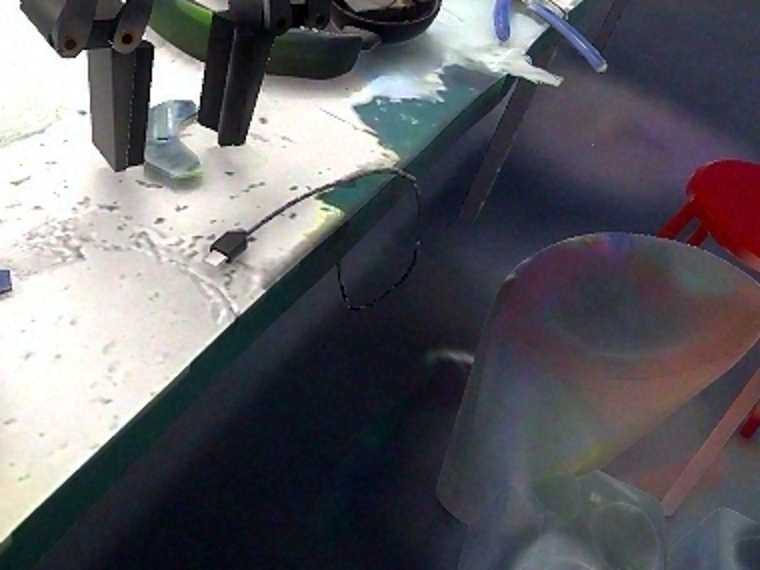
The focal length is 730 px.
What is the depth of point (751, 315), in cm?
92.0
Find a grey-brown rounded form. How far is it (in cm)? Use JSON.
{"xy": [631, 317], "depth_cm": 90.6}
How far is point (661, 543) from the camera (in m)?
0.94
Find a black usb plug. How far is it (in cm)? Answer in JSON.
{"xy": [231, 251], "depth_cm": 28.0}
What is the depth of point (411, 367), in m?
1.28
